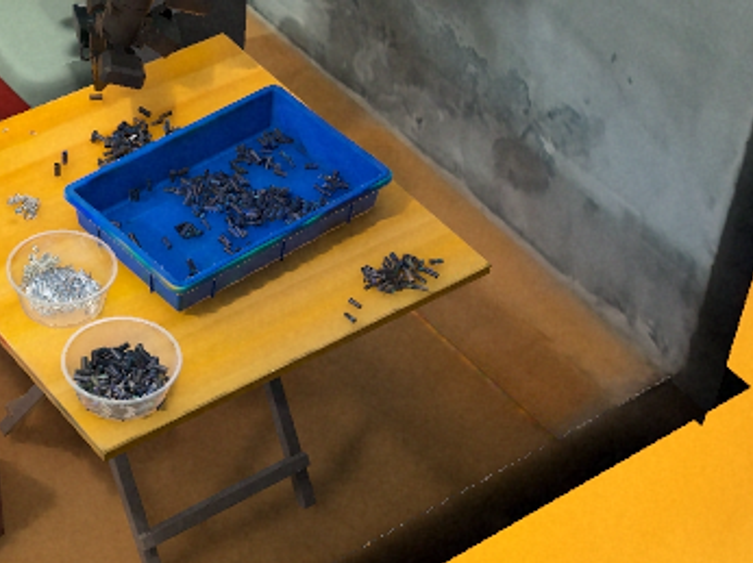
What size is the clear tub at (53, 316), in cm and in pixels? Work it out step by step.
Actual size ≈ 13.9 cm
Opposite edges: (6, 279), (114, 279)
Apparent size = 114 − 6 = 108 px
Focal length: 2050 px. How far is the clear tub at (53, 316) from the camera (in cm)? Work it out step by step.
Depth = focal length × actual size ÷ apparent size = 2050 × 13.9 ÷ 108 = 263.8 cm
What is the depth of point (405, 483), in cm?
305.7
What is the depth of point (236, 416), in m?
3.143
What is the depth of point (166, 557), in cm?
294.2
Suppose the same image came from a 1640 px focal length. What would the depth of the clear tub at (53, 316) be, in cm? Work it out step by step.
Depth = focal length × actual size ÷ apparent size = 1640 × 13.9 ÷ 108 = 211.1 cm
